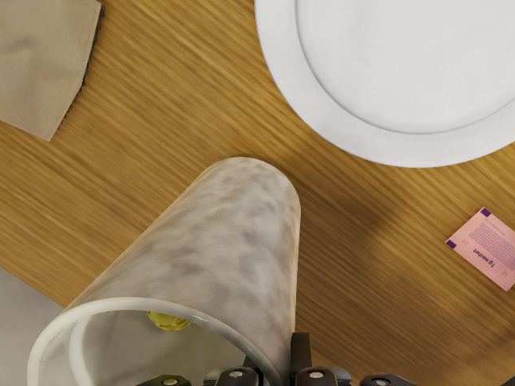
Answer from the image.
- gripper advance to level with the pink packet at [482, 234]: 14 cm
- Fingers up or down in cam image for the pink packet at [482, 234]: Up
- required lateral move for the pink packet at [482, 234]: Right
